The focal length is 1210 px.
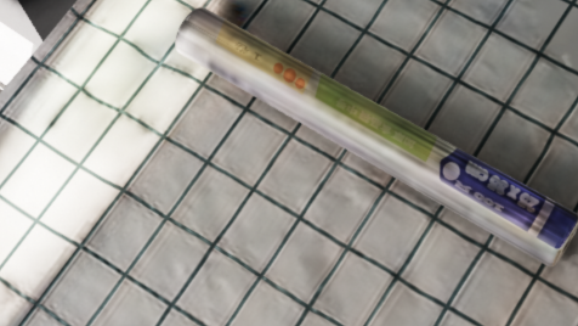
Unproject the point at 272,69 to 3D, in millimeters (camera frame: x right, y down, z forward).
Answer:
(-11, -63, 821)

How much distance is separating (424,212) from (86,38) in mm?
281

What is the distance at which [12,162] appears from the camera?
2.807 feet

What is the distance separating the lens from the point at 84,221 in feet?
2.730

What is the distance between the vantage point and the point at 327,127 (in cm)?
80.9

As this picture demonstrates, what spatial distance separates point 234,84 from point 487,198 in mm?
195

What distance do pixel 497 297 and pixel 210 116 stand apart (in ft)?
0.769

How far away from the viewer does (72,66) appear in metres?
0.880

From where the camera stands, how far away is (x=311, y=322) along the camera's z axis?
78.8 cm

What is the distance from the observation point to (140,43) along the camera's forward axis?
2.893 feet

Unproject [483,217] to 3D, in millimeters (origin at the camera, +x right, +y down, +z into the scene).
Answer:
(124, 34, 773)

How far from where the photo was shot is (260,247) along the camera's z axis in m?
0.812

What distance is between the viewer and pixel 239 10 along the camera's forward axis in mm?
883

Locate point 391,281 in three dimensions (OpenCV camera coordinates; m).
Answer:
(0.067, 0.077, 0.792)

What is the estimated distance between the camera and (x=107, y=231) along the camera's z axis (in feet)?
2.715

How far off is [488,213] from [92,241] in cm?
26.6
